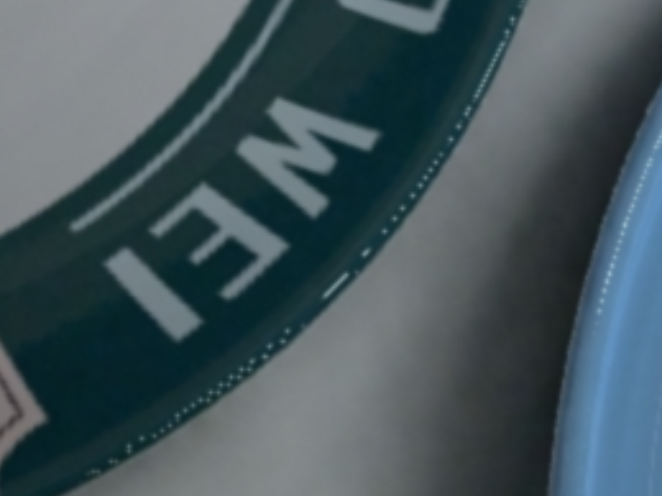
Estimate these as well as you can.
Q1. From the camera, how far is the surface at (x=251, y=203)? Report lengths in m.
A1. 0.123 meters

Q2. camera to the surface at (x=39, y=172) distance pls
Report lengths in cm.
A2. 12.3 centimeters

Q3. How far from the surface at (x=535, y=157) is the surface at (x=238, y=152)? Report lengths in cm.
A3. 4.0 centimeters

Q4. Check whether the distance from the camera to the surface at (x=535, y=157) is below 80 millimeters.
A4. nope

